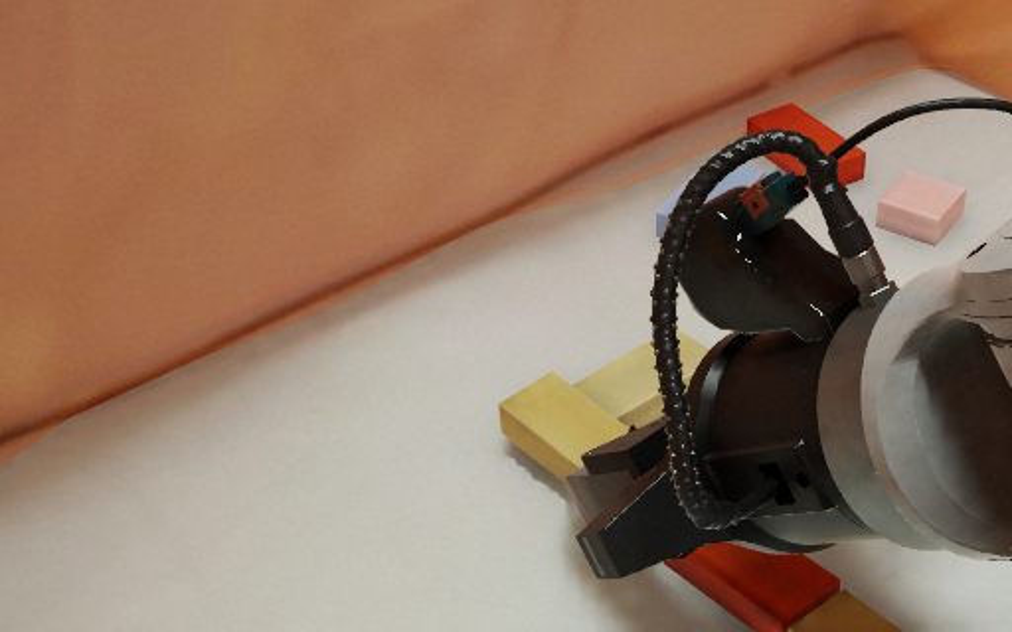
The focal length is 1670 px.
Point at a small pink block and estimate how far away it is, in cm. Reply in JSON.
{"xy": [937, 210], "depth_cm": 74.4}
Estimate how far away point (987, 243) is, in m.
0.393
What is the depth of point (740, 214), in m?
0.488
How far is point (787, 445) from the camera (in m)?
0.468
